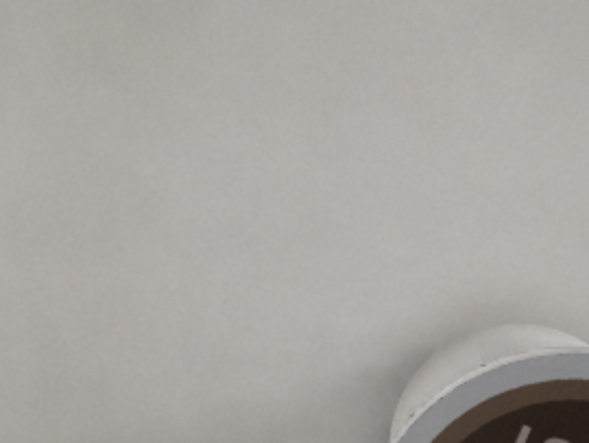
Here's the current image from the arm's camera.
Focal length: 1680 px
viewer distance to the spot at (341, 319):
242 mm
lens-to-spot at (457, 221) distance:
240 mm
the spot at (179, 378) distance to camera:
243 mm
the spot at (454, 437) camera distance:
199 mm
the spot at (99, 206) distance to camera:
239 mm
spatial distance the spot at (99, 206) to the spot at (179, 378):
28 mm
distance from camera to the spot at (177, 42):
235 mm
